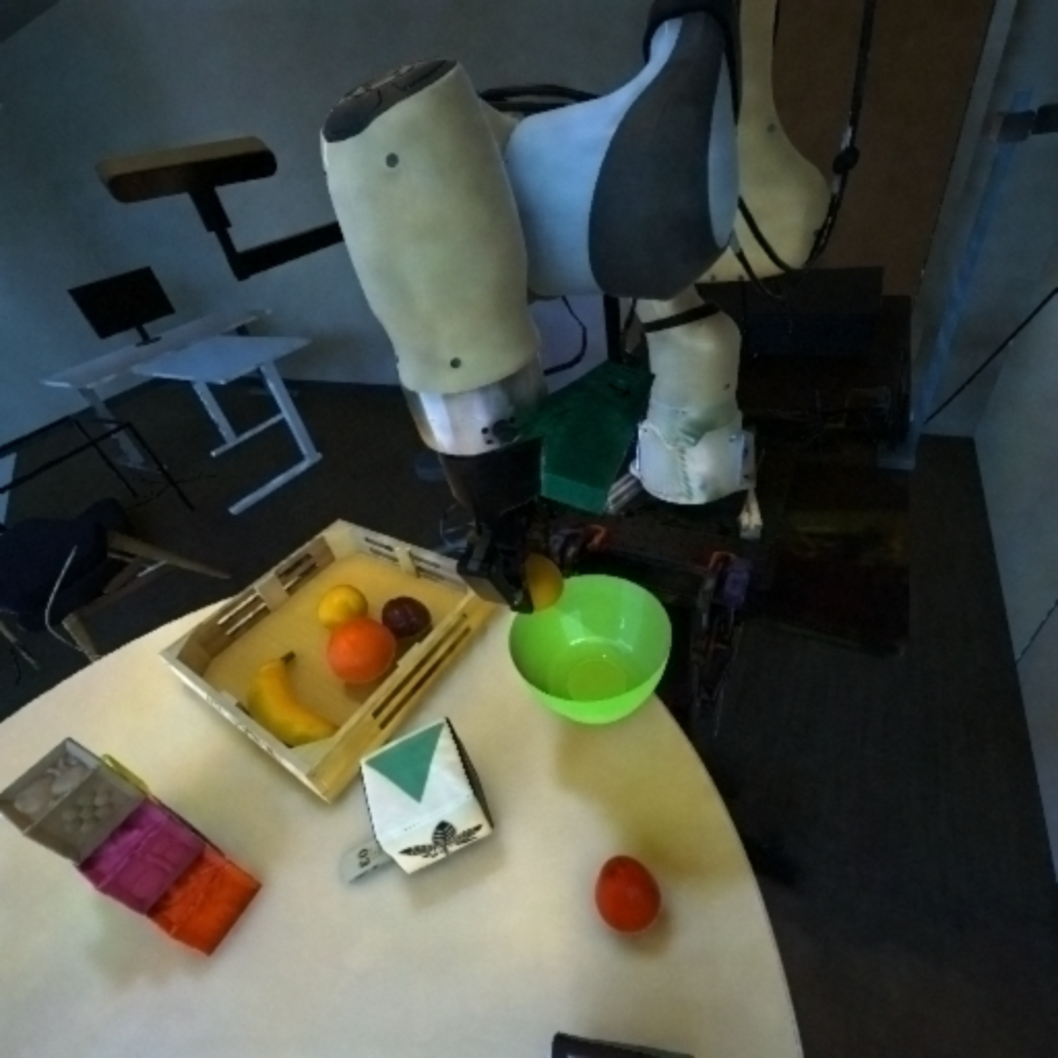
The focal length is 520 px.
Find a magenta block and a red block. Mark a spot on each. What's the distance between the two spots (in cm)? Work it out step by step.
Magenta block: pixel (151, 864), depth ≈ 38.8 cm
Red block: pixel (189, 922), depth ≈ 39.0 cm
Difference across the image ≈ 5.2 cm
Depth difference = 39.0 - 38.8 = 0.2 cm
Distance = √(difference across the image² + depth difference²) = √(5.2² + 0.2²) = 5.2 cm
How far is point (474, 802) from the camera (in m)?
0.394
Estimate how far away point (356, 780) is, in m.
0.500
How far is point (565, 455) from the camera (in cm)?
29.6
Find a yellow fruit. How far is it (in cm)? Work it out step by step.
Pixel: (542, 581)
Opposite edges: (539, 553), (551, 607)
Span in the image = √((551 - 539)² + (607 - 553)²) = 55 px
True span ≈ 4.8 cm
Depth = focal length · true span / span in the image = 520 · 4.8 / 55 = 45.4 cm
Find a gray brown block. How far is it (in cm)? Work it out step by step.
Pixel: (46, 811)
Opposite edges: (34, 764), (107, 837)
Span in the image = √((107 - 34)² + (837 - 764)²) = 103 px
True span ≈ 7.5 cm
Depth = focal length · true span / span in the image = 520 · 7.5 / 103 = 37.9 cm
